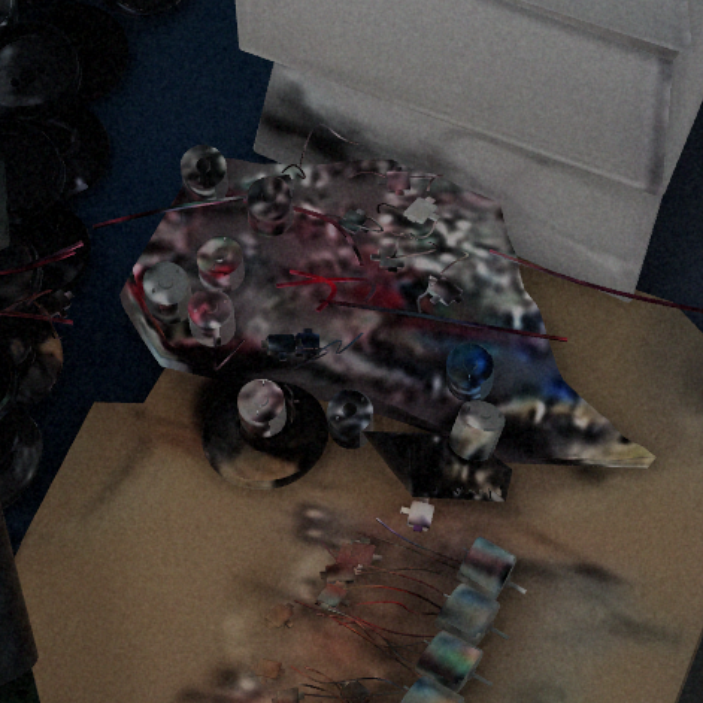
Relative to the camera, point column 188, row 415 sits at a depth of 1.66 m.
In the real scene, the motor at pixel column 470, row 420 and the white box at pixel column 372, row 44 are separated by 0.20 m, point to point.
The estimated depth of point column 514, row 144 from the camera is 1.59 m.
